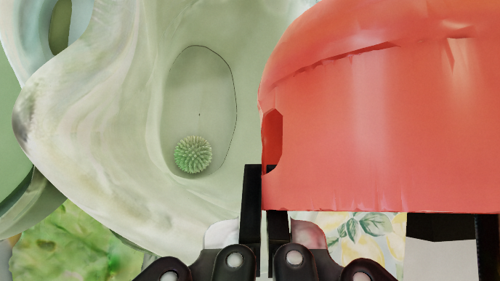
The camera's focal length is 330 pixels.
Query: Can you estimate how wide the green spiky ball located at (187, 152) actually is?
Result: 4.4 cm
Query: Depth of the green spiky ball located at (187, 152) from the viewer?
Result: 36.7 cm
